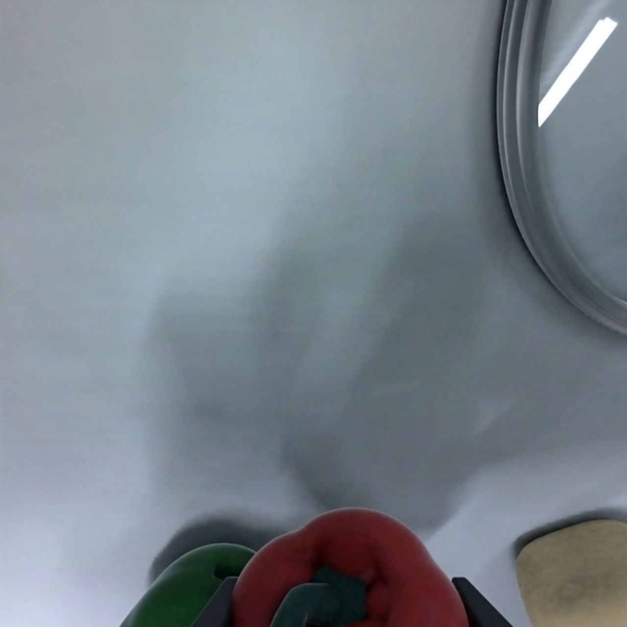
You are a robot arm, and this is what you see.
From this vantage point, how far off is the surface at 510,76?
Looks like 3.2 inches.
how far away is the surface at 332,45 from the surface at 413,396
The distance is about 4.3 inches.
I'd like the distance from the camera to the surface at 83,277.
It's about 4.5 inches away.
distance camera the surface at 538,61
Close to 3.1 inches.
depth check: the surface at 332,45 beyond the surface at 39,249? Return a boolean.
false
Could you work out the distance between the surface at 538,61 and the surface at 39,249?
Approximately 5.4 inches.
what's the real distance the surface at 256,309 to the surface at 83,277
Best guess: 2.1 inches.
